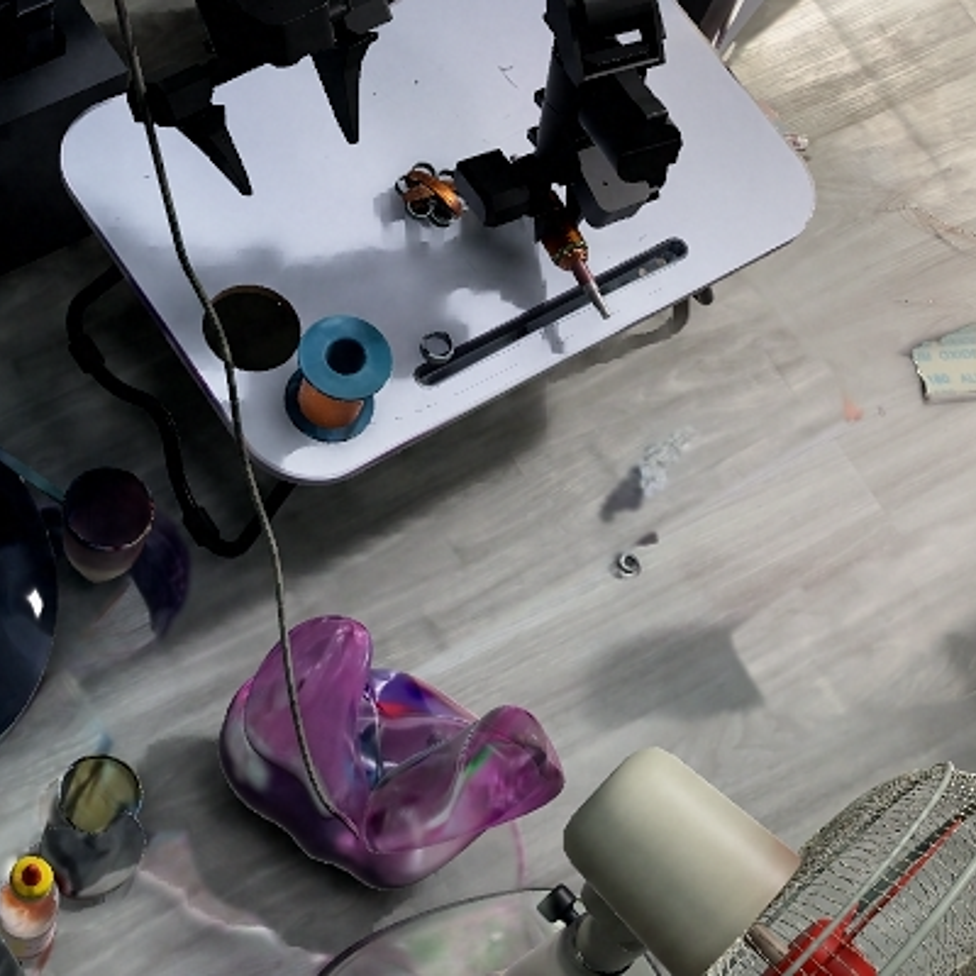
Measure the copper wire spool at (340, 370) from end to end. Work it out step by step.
Physical size ≈ 10.8 cm
Edge pixels: (317, 441), (358, 317)
Size in the image = √((358 − 317)² + (441 − 317)²) = 131 px
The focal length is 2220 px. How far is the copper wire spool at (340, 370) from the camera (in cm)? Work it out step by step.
Distance from the camera = focal length × physical size / size in the image = 2220 × 10.8 / 131 = 183.0 cm
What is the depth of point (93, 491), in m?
1.912
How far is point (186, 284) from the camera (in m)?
1.822
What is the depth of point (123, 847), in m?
1.840
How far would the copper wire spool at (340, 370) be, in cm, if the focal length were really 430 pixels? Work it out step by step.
Distance from the camera = focal length × physical size / size in the image = 430 × 10.8 / 131 = 35.5 cm
